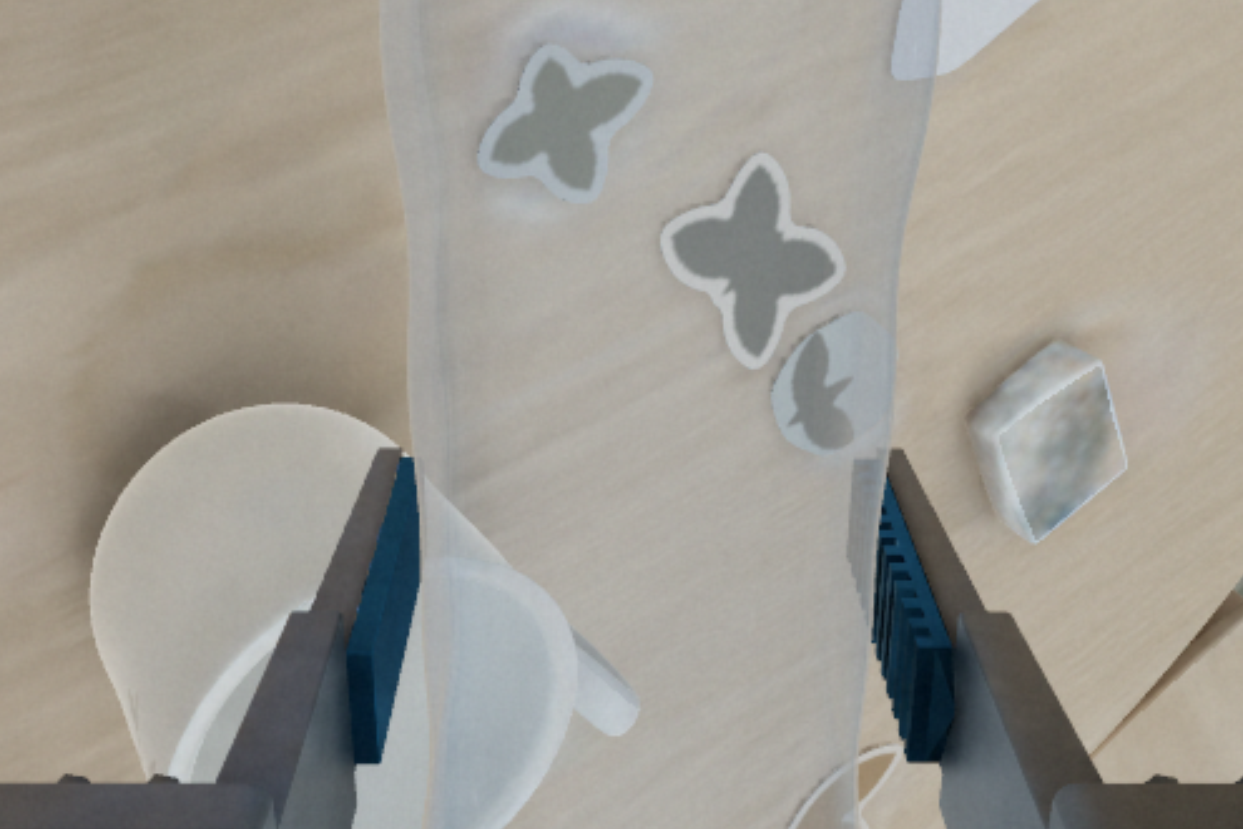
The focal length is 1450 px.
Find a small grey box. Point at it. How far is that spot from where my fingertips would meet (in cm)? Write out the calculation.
Where the fingertips would meet: at (639, 503), depth ≈ 21.1 cm
Small grey box: at (1063, 450), depth ≈ 54.3 cm
Ahead = object depth - fingertip depth = 54.3 - 21.1 = 33.2 cm
Right of the fingertips ≈ 16.6 cm
Down from the fingertips ≈ 2.5 cm
Distance = sqrt(ahead^2 + right^2 + down^2) = sqrt(33.2^2 + 16.6^2 + 2.5^2) = 37.2 cm
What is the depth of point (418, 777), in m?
0.348
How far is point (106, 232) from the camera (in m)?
0.339
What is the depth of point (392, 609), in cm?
17.8
